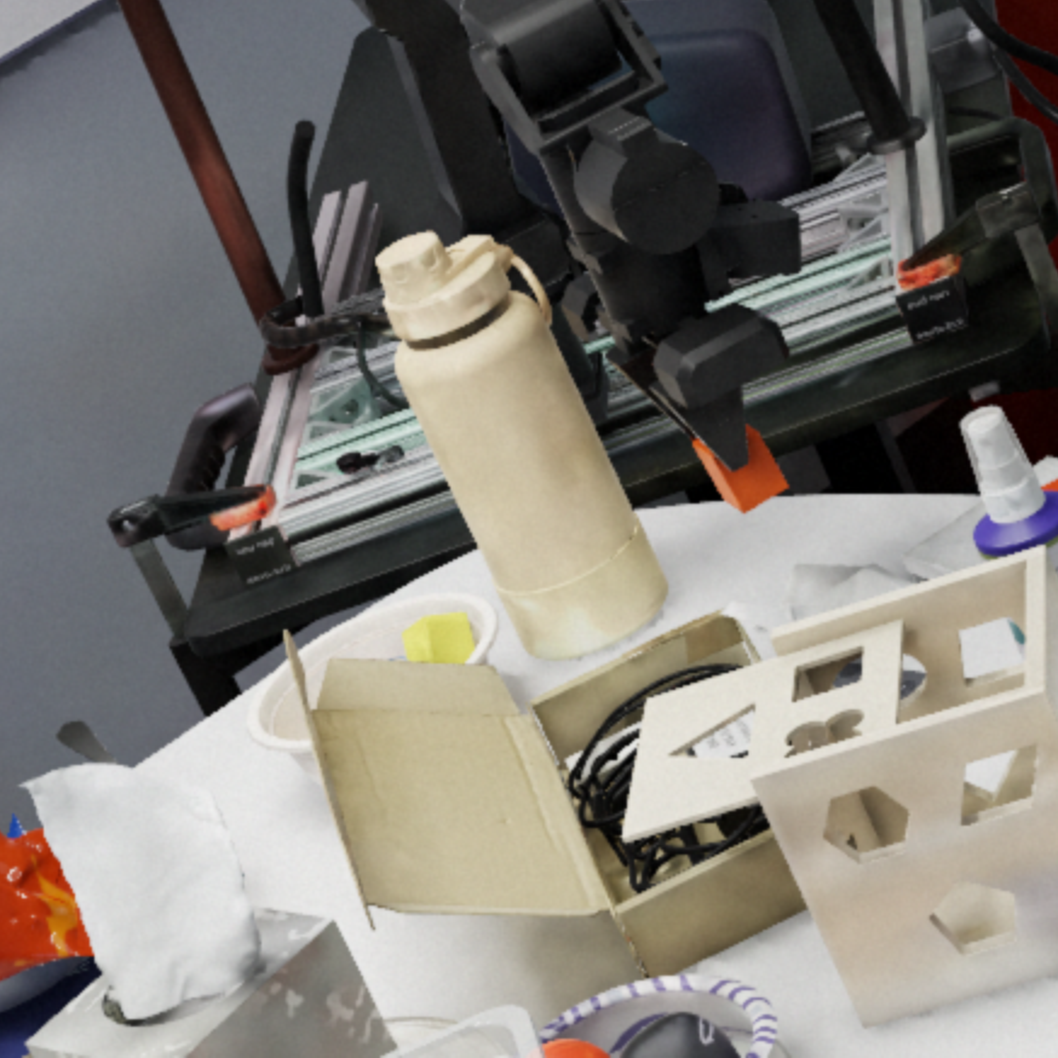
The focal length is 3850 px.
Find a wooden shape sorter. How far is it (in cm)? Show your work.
Location: (945, 875)
Edges: (822, 612), (944, 1006)
Apparent size = √((944 - 822)² + (1006 - 612)²) = 412 px
True size ≈ 19.8 cm
Depth = focal length · true size / apparent size = 3850 · 19.8 / 412 = 185.0 cm
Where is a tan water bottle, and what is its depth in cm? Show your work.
Location: (521, 499)
Edges: (462, 327), (610, 646)
Apparent size = √((610 - 462)² + (646 - 327)²) = 352 px
True size ≈ 21.0 cm
Depth = focal length · true size / apparent size = 3850 · 21.0 / 352 = 229.7 cm
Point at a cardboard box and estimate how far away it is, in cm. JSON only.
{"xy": [412, 768], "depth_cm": 201.5}
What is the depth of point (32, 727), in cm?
350.7
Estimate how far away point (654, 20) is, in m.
2.683
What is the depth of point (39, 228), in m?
3.447
